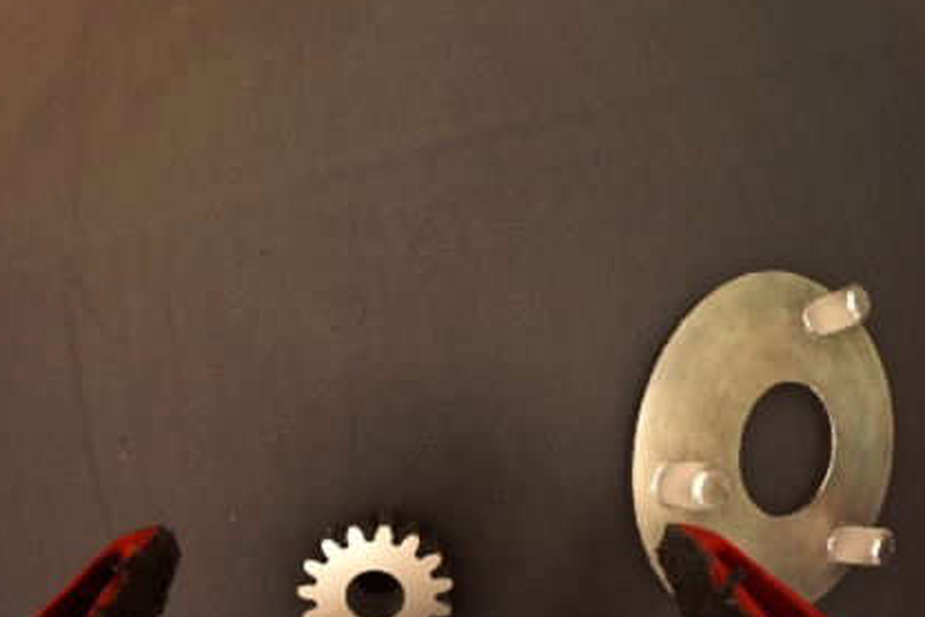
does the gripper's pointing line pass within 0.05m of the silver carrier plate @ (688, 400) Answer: No.
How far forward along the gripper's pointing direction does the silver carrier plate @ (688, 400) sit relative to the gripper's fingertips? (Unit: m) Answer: 0.067m.
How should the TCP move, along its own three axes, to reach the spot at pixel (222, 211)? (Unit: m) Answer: 0.069m left, 0.057m up and 0.109m forward in the gripper frame.
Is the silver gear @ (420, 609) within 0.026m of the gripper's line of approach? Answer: No.
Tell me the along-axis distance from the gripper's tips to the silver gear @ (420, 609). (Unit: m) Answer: About 0.025m, forward only.
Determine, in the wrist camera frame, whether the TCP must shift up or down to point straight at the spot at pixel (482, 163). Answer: In the picture, up.
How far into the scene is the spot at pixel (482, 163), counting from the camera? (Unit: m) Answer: 0.189m from the camera.
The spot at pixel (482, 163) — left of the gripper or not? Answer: No.
